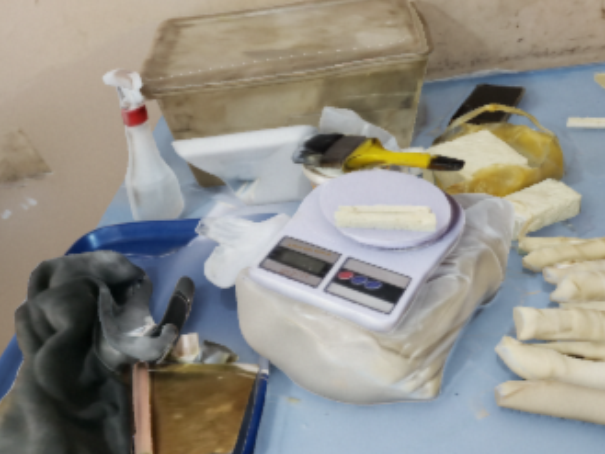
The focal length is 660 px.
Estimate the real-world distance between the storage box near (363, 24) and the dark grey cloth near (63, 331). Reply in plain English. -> It's about 0.613 m.
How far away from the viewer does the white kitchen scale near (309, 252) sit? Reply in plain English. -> Depth: 0.661 m.
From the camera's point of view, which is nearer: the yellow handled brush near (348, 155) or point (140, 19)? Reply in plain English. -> The yellow handled brush near (348, 155) is nearer.
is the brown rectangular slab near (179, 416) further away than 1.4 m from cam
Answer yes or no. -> no
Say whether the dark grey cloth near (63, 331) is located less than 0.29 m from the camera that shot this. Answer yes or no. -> no
